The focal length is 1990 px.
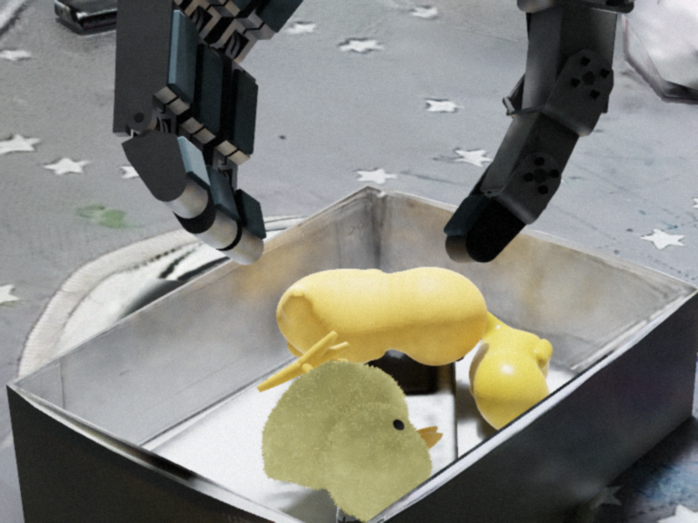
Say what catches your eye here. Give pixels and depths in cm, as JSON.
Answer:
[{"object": "yellow plush chick", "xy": [321, 418], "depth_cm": 82.8}]

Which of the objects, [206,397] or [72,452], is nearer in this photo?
[72,452]

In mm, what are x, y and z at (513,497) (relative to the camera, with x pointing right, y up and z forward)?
(68, -97, 821)

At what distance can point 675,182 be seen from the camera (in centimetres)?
119.7

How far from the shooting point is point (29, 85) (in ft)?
4.365

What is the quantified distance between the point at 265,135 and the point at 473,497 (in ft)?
1.657

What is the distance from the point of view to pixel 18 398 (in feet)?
2.682

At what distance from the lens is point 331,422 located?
0.827m

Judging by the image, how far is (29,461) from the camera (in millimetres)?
830

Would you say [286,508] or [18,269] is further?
[18,269]

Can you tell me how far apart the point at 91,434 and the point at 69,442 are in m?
0.015

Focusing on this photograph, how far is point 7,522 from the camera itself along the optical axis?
0.861 meters

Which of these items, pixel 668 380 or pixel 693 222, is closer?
pixel 668 380

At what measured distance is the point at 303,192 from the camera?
117.8cm

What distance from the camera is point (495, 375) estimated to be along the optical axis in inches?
35.87

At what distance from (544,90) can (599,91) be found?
0.023m

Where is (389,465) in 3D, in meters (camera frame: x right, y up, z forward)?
(0.016, -0.082, 0.805)

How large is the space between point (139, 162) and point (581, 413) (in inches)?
9.27
